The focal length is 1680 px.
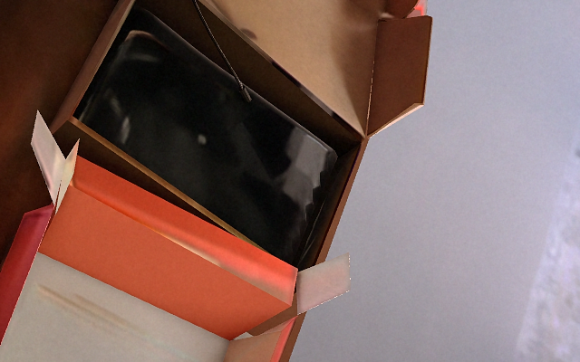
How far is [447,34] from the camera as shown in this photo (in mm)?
3485

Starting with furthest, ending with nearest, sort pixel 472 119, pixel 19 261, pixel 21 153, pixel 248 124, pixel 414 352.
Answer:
pixel 472 119
pixel 414 352
pixel 248 124
pixel 21 153
pixel 19 261

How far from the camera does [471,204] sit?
334.3cm

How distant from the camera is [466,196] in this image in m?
3.34

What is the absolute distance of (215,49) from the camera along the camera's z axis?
2.15m

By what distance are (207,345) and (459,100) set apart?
1.57 m

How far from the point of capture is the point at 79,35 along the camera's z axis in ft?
6.86

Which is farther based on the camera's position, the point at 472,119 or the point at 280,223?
the point at 472,119

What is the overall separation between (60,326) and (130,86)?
320 millimetres

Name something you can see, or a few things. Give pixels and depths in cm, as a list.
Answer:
- black cable (246, 96): 210.9 cm

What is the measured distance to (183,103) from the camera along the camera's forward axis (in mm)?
2064

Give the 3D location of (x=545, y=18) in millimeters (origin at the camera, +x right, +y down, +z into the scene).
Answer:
(557, -355, 3667)

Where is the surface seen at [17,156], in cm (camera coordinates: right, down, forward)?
(-32.0, -2.9, 197.4)

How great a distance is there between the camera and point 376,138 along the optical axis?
10.737 ft

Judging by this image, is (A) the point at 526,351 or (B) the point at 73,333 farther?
(A) the point at 526,351

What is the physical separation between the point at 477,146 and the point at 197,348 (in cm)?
155.4

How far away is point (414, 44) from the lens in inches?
89.79

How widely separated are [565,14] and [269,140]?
1.75 metres
